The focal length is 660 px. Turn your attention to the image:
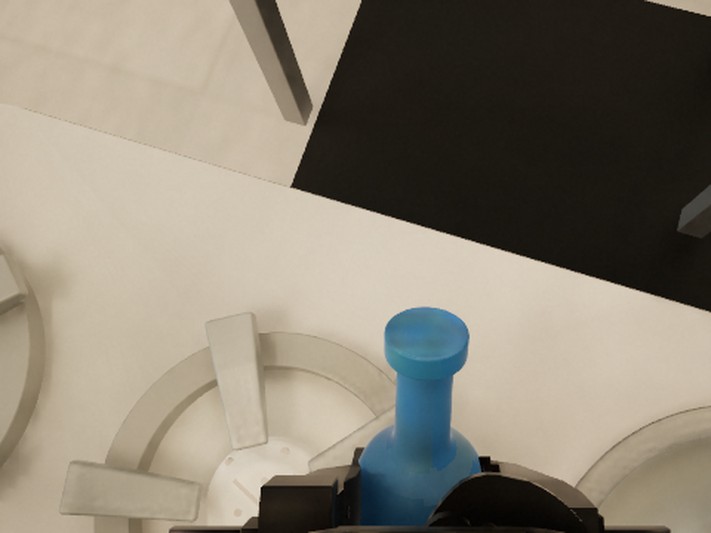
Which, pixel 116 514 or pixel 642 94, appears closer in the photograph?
pixel 116 514

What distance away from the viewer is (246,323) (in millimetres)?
251

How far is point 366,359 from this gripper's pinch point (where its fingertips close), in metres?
0.091

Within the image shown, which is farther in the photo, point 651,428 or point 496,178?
point 496,178

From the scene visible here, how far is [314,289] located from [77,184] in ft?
0.382

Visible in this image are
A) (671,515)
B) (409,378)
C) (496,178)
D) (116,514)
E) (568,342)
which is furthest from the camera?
(496,178)

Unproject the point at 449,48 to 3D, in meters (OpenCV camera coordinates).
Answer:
(0.121, -0.281, 0.847)

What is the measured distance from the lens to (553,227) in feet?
2.547

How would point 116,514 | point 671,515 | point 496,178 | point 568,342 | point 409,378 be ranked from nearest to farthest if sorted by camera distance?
point 409,378 < point 116,514 < point 568,342 < point 671,515 < point 496,178

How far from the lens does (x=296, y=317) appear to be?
0.900 feet

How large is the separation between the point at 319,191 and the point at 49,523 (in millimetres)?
590

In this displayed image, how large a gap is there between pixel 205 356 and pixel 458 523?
17.0 cm

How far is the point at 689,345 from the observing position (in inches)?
10.03

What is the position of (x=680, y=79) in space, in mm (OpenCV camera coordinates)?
(407, -235, 804)

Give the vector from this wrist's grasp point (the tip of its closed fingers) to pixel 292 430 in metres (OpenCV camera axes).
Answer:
(-0.041, 0.002, 0.090)

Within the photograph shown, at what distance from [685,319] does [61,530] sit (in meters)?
0.259

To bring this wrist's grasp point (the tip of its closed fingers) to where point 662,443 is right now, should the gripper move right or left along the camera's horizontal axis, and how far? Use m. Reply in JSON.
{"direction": "right", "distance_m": 0.101}

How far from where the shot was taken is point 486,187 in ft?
2.615

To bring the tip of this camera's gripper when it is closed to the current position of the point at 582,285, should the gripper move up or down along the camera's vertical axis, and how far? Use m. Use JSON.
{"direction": "up", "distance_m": 0.054}

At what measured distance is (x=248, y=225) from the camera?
286 mm

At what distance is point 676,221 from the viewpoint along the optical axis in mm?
762

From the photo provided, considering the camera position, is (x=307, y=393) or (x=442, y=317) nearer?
(x=442, y=317)

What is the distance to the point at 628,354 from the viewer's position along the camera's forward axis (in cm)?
25.6

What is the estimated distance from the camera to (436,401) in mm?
134

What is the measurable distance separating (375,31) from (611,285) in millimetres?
681

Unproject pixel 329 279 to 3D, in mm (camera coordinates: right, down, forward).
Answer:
(-11, 5, 277)
